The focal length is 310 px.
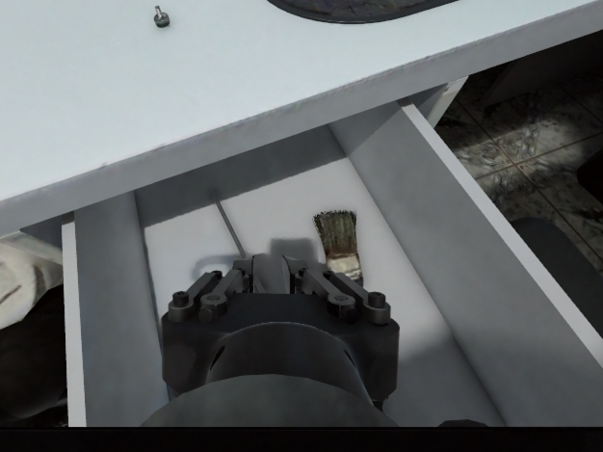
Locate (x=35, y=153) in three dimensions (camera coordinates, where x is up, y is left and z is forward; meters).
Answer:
(0.044, 0.164, 0.153)

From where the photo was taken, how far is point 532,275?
0.214 metres

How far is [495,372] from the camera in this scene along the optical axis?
0.293 metres

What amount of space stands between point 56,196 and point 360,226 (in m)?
0.287

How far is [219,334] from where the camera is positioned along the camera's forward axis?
11.1cm

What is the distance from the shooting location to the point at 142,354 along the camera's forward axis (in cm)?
25.8

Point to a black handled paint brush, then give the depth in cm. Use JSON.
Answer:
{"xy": [335, 230], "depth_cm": 34.4}

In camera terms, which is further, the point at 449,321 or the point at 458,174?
the point at 449,321

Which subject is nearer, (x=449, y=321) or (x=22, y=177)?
(x=22, y=177)

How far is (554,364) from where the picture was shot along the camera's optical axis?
231mm

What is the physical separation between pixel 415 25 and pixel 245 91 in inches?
4.77

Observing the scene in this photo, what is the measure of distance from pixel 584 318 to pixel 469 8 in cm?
19.6

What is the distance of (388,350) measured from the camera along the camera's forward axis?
126 millimetres

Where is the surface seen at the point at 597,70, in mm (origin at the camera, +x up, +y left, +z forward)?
(607, -1055, 1325)

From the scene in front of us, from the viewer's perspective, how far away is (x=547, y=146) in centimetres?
119.4

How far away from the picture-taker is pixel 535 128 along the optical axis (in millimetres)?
1216

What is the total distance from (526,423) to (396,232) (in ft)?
0.541

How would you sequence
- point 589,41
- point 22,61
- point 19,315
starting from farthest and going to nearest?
point 589,41
point 19,315
point 22,61
